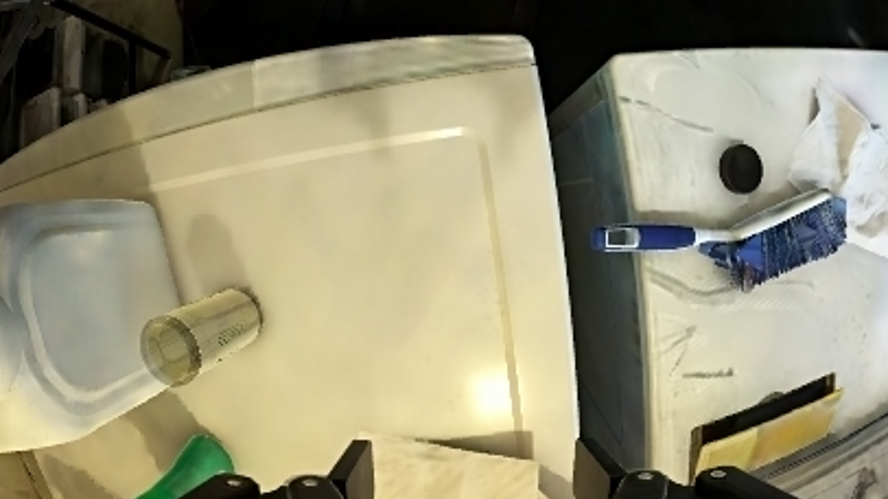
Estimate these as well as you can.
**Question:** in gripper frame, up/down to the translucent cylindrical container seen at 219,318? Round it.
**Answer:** Up: 4 centimetres.

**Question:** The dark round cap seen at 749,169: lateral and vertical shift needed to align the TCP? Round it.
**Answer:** Right: 29 centimetres; up: 17 centimetres.

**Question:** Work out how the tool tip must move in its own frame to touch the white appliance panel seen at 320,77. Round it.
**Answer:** Left: 11 centimetres; up: 22 centimetres; forward: 15 centimetres.

